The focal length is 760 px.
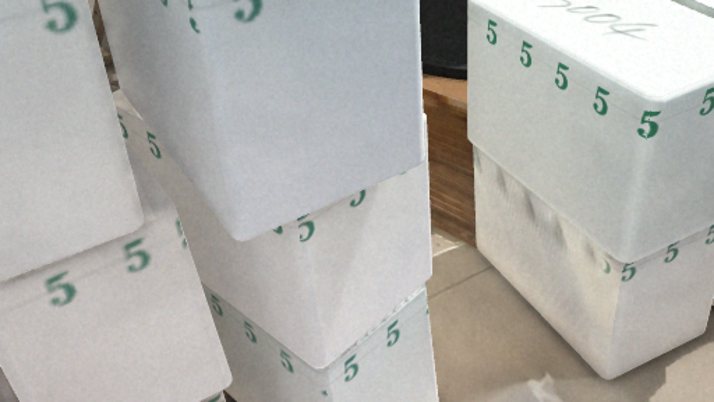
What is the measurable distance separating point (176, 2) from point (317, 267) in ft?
0.73

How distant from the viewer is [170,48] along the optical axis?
1.478ft

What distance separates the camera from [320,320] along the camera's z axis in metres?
0.58

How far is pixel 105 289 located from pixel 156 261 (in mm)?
38

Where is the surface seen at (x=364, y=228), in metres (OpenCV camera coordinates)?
(0.006, 0.020, 0.575)

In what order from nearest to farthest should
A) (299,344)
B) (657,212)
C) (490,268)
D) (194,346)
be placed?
(194,346)
(299,344)
(657,212)
(490,268)

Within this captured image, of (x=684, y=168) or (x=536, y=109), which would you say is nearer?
(x=684, y=168)

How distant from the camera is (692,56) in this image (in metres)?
0.62

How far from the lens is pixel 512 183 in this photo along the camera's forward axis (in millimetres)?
830

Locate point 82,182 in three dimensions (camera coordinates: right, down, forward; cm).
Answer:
(-16.2, -1.1, 45.1)

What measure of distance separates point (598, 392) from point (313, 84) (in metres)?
0.51

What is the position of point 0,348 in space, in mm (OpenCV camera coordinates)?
(-227, 94, 487)

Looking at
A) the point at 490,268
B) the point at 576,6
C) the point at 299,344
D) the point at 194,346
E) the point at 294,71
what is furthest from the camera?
the point at 490,268

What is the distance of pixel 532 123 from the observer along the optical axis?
0.72m

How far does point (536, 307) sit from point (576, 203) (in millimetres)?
212

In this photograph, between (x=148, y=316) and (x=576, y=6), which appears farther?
(x=576, y=6)

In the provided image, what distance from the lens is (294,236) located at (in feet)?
1.73

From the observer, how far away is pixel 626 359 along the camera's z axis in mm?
787

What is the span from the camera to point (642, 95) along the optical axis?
58.1 centimetres

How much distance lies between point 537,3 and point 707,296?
35.3cm

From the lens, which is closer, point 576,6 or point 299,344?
point 299,344

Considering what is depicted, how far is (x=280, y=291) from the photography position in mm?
584

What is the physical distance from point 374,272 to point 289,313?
7.4cm
